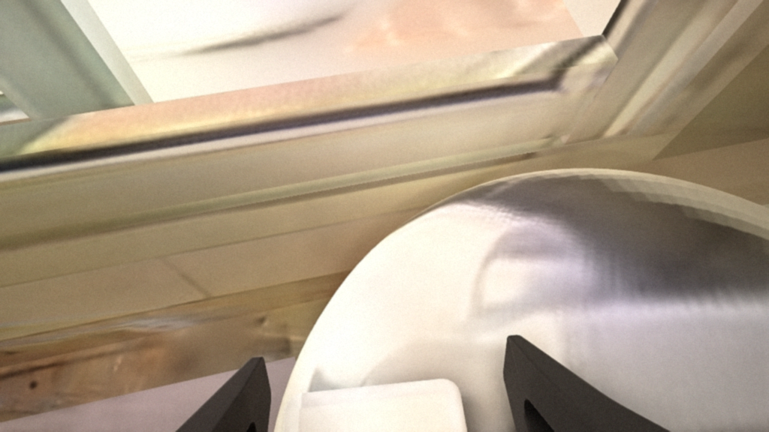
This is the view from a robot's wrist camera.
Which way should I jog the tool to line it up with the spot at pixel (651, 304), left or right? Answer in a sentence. The spot at pixel (651, 304) is positioned to the gripper's right.
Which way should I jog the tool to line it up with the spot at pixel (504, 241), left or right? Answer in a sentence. The spot at pixel (504, 241) is positioned to the gripper's right.
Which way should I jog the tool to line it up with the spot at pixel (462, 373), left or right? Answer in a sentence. The spot at pixel (462, 373) is positioned to the gripper's right.
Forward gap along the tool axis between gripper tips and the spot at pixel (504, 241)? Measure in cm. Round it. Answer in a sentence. In the gripper's forward direction, the gap from the tips to the spot at pixel (504, 241) measures 5cm.
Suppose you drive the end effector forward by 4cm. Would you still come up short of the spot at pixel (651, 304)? Nope
